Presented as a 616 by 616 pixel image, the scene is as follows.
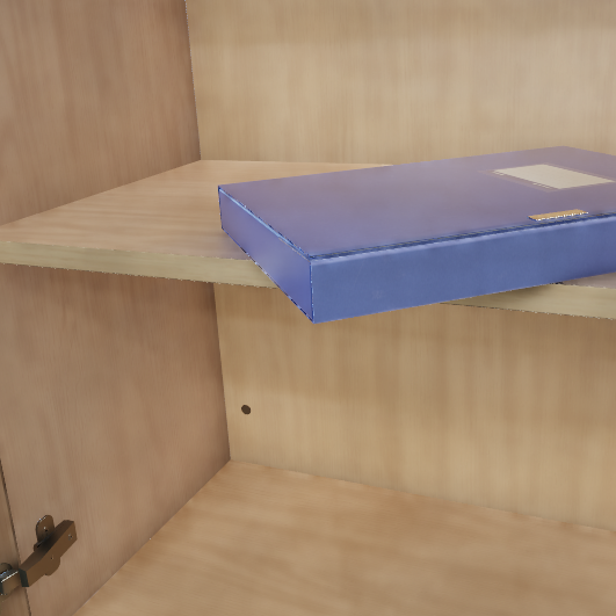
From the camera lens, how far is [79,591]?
33.66 inches

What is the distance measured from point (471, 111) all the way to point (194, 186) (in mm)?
294

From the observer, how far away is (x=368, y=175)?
636 mm

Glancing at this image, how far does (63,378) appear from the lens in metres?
0.800

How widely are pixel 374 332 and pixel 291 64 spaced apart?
0.320m

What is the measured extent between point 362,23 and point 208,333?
42.3 cm

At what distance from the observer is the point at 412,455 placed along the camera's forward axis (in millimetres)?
999

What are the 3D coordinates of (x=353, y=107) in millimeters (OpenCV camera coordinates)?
(49, -218, 882)

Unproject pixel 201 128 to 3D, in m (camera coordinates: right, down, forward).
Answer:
(-0.127, -0.214, 0.970)

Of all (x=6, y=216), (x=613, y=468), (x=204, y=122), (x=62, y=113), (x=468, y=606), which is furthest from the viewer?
(x=204, y=122)

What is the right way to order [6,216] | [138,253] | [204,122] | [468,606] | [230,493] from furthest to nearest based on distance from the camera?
1. [230,493]
2. [204,122]
3. [468,606]
4. [6,216]
5. [138,253]

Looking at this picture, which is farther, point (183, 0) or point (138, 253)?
point (183, 0)

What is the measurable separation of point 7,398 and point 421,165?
1.369 ft

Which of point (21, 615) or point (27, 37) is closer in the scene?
point (27, 37)

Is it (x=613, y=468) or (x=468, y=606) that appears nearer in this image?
(x=468, y=606)

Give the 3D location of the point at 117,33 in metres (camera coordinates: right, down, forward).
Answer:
(-0.192, -0.278, 0.823)

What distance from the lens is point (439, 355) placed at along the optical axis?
93.9cm

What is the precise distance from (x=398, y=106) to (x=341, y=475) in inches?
18.62

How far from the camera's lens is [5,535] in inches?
29.51

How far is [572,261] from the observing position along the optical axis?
1.565ft

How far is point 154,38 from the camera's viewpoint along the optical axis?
0.879 m

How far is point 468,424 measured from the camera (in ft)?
3.125

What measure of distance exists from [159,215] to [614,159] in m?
0.381
